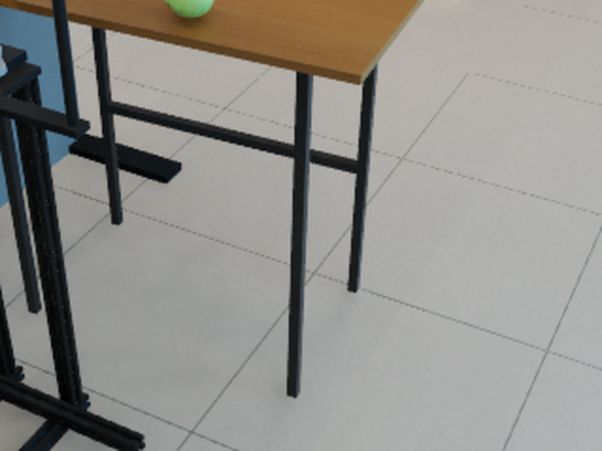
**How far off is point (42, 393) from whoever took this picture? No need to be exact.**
1.8 metres

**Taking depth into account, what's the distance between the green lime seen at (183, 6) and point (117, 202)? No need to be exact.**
0.9 metres

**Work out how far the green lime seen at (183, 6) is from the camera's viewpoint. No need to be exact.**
1.4 metres

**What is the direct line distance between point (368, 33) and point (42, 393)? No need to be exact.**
0.9 metres

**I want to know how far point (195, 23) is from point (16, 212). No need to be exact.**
0.6 metres

